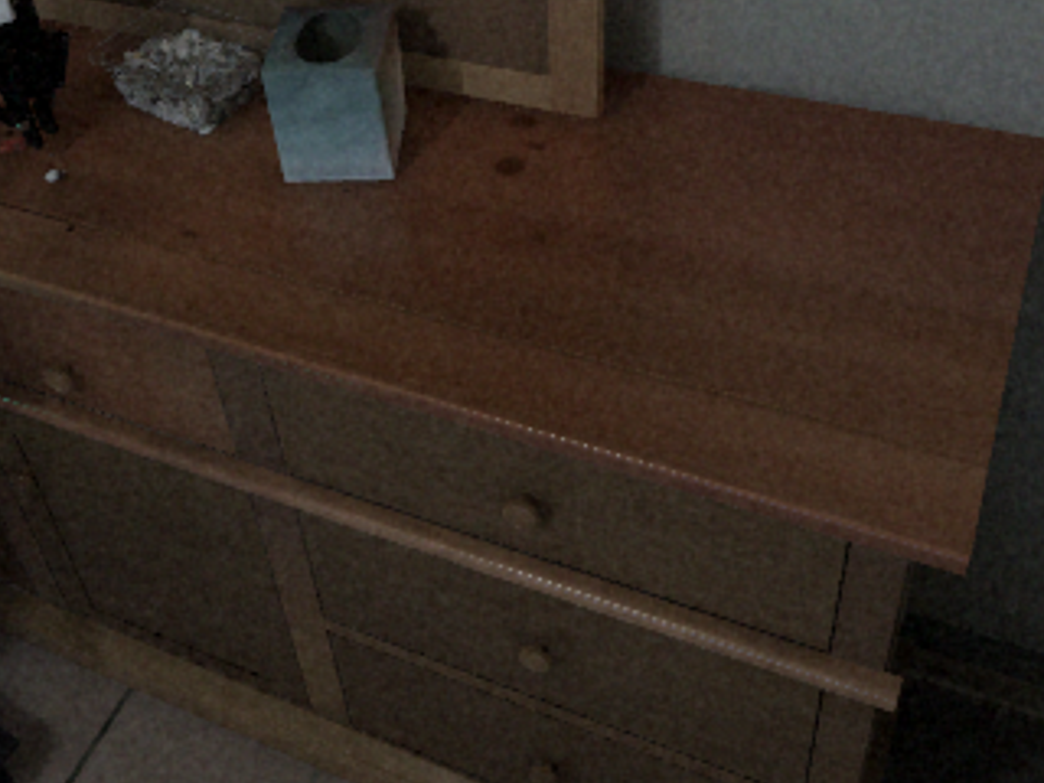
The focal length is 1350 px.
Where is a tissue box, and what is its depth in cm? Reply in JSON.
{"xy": [318, 109], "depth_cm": 128.1}
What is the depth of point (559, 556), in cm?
127.8
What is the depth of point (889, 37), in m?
1.267
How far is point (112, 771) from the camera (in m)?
1.854
